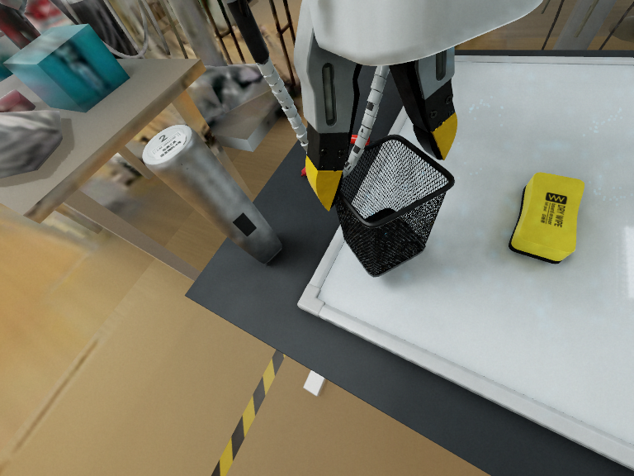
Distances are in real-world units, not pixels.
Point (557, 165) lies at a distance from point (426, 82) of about 32.5cm.
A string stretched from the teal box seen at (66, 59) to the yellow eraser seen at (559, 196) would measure 120.8cm.
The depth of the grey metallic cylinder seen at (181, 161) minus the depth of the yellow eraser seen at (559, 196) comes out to -9.2cm.
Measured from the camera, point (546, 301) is 26.6cm away.
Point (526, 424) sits 22.8cm from the camera.
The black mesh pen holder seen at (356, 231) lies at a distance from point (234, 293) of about 21.8cm.
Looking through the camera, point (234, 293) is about 35.8cm away.
